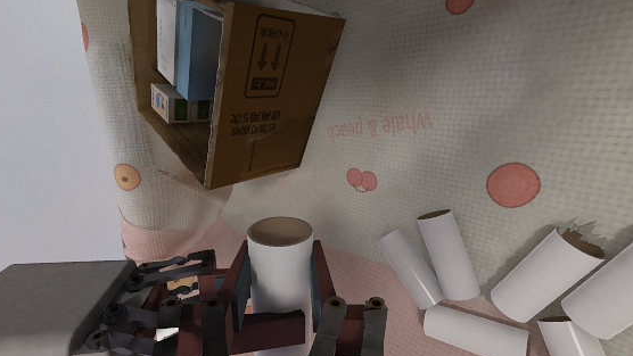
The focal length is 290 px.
Tell me the depth offset from the point at column 367, row 339 to the white paper tube at column 470, row 328. Answer in millimeters.
228 mm
Tell me how far into the scene the point at column 447, row 270 sits, measured from the camera. Answer in millimeters.
352 mm
What depth would a depth sensor at the camera report for the brown cardboard box at column 261, row 41? Answer in millimeters.
339 mm
Estimate the real-world distance between the brown cardboard box at column 261, row 41 and the point at column 447, row 270. Answer in millimeters.
346 mm
How far is the point at column 182, row 69 from me, looking through this camera? Answer in millimeters.
488 mm
What distance separates the point at column 367, row 339 from the white paper tube at column 470, row 328? Answer in millimeters.
297 mm
Distance to the point at column 319, row 96 exceeds distance to the point at column 299, row 17 by how much? Answer in millimeters.
116 mm
